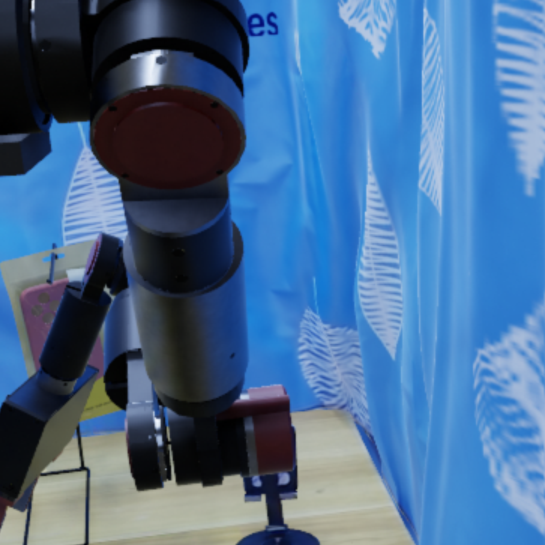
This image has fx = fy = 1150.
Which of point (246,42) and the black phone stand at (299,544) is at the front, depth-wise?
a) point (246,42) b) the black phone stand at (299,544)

a) point (246,42)

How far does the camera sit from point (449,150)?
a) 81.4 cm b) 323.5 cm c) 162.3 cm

a) 81.4 cm

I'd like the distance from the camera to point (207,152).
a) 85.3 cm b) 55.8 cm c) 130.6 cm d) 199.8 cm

b) 55.8 cm

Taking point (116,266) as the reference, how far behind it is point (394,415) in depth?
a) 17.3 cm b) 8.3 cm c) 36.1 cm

a) 17.3 cm

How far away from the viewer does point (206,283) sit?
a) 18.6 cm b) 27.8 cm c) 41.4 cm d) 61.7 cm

d) 61.7 cm

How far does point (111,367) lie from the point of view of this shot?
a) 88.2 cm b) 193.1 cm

a) 88.2 cm

